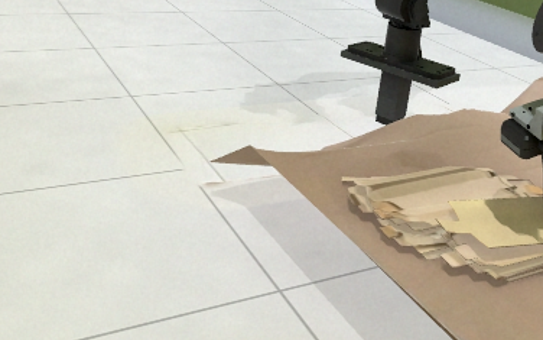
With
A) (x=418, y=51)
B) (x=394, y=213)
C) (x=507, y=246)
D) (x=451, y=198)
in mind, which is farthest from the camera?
(x=418, y=51)

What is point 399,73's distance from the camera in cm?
112.9

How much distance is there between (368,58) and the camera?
1.17 m

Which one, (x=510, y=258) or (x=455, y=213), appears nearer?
(x=510, y=258)

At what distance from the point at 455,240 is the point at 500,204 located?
7.5 cm

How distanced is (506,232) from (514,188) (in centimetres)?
12.3

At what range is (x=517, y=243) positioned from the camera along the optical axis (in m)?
0.60

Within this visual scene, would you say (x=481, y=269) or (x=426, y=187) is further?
(x=426, y=187)

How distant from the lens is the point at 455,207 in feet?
2.11

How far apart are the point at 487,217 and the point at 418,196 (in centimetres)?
8.2

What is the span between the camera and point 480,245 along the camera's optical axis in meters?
0.62

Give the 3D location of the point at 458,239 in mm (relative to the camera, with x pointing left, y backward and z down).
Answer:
(-182, -624, 67)

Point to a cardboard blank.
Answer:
[504, 220]

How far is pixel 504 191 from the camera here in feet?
2.36

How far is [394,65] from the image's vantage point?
1.14 meters

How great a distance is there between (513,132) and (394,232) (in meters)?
0.15

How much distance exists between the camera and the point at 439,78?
1.09m

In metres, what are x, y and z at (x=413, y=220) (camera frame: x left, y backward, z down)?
(-0.142, -0.639, 0.050)
